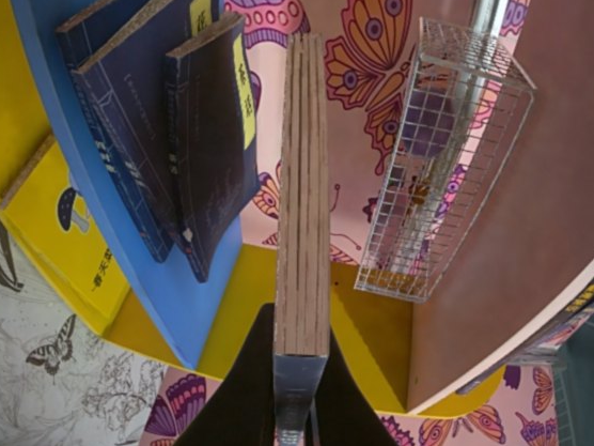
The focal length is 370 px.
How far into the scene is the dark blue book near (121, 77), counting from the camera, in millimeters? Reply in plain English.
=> The dark blue book near (121, 77) has a depth from the camera of 143 mm.
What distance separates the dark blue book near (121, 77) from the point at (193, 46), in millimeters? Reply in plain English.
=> Straight-line distance, the dark blue book near (121, 77) to the point at (193, 46): 52 mm.
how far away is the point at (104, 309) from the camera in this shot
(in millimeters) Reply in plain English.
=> The point at (104, 309) is at a depth of 363 mm.
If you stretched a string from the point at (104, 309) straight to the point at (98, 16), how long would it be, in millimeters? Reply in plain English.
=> The distance of the point at (104, 309) from the point at (98, 16) is about 332 mm.
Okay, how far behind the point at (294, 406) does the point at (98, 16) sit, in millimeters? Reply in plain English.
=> Seen from the camera, the point at (98, 16) lies further off than the point at (294, 406) by about 51 mm.
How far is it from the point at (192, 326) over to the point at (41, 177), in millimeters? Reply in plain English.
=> The distance of the point at (192, 326) from the point at (41, 177) is about 216 mm.
